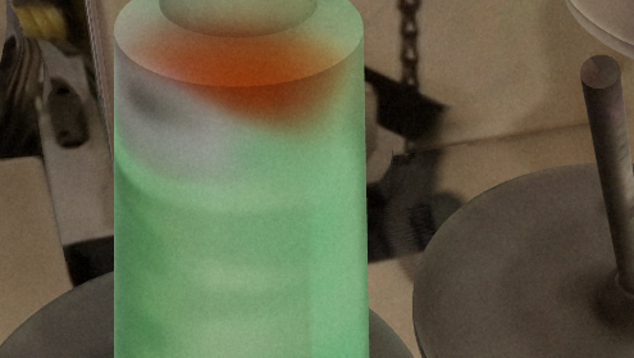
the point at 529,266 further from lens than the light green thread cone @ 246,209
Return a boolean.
True
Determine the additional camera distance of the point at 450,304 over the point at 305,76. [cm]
Roughly 13.1cm.
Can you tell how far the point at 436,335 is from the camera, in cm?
Roughly 28.4cm.
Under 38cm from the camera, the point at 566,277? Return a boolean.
True
